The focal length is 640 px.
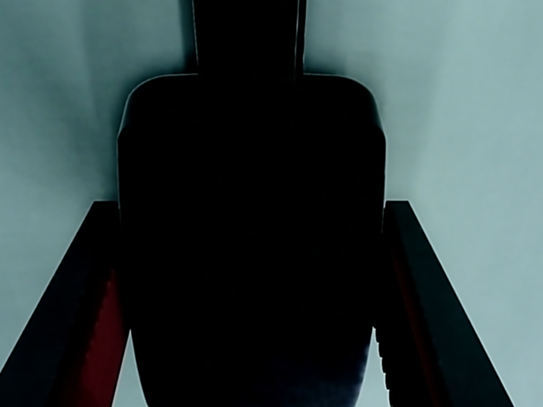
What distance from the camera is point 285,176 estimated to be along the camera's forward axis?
0.10 m

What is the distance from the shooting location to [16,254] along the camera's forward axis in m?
0.17

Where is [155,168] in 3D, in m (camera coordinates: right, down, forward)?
(-0.019, -0.006, 0.105)

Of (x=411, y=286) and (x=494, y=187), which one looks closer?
(x=411, y=286)

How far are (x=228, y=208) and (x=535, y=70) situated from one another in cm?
7.0

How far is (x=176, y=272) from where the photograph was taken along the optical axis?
0.379 ft

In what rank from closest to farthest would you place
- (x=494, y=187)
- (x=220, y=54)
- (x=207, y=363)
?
1. (x=220, y=54)
2. (x=207, y=363)
3. (x=494, y=187)

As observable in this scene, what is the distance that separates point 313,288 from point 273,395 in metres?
0.03

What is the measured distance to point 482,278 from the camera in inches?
7.03

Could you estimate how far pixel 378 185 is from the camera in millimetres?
109

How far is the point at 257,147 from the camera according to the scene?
10.3 cm

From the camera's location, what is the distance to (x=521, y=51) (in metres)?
0.13

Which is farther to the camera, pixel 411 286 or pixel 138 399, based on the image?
pixel 138 399

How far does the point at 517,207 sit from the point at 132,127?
10.0 cm

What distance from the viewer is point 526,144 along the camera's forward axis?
0.473ft

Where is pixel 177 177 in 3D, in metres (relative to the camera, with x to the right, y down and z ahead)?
(-0.015, -0.004, 0.105)

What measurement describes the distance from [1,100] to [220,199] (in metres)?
0.06
